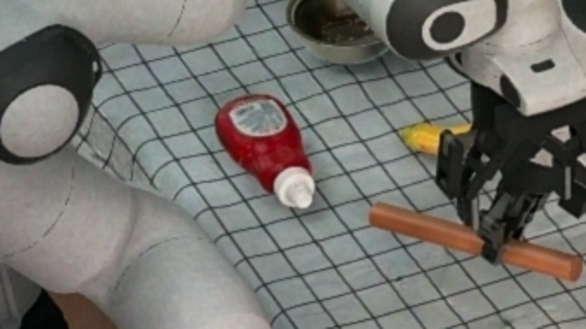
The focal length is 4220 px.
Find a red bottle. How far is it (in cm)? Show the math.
Position in the image: (259, 128)
Endpoints: (232, 158), (296, 124)
Apparent size = √((296 - 232)² + (158 - 124)²) = 72 px
Physical size ≈ 7.5 cm
Depth = focal length × physical size / apparent size = 4220 × 7.5 / 72 = 439.6 cm
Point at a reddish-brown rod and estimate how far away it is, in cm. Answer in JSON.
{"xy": [452, 240], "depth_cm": 417.3}
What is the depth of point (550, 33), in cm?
365.0
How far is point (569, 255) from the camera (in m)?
4.116
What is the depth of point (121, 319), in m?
3.608
